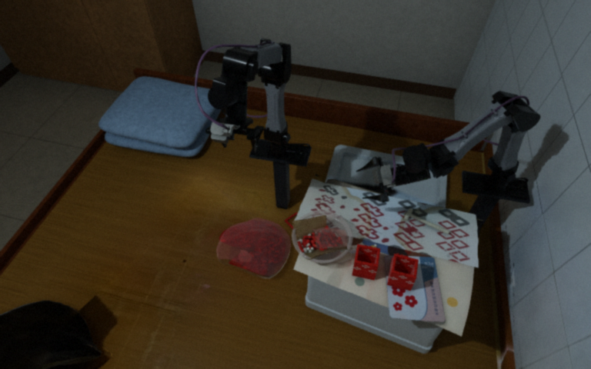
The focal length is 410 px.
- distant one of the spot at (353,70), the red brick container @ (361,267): spot at (353,70)
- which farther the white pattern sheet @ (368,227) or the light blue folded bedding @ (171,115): light blue folded bedding
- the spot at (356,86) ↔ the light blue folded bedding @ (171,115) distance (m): 1.6
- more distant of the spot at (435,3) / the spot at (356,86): spot at (356,86)
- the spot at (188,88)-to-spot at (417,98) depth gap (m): 0.9
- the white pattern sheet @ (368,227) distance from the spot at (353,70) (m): 2.0
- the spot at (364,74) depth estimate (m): 3.1
